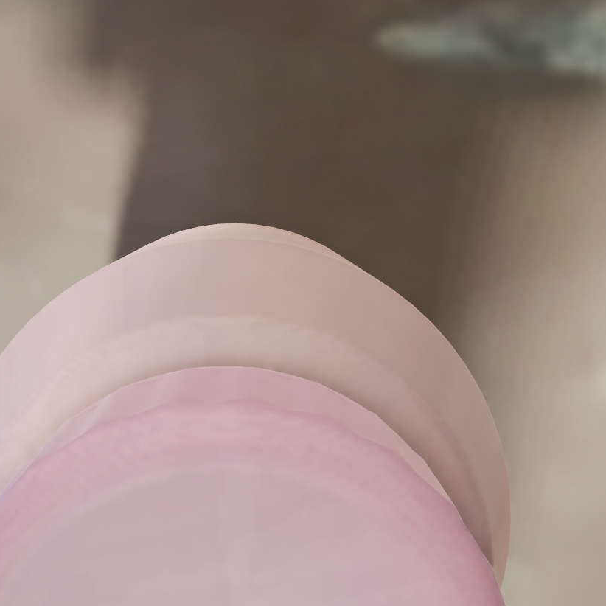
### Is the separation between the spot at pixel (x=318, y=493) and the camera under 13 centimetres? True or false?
true

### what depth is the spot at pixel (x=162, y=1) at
29.7 centimetres

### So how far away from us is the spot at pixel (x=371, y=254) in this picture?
30.6 centimetres

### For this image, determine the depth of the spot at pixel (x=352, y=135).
30.3 centimetres

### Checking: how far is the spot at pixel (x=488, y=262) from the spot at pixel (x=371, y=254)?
3.1 centimetres

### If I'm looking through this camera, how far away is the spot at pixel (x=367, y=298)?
14.7 centimetres

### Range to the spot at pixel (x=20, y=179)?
30.0 centimetres

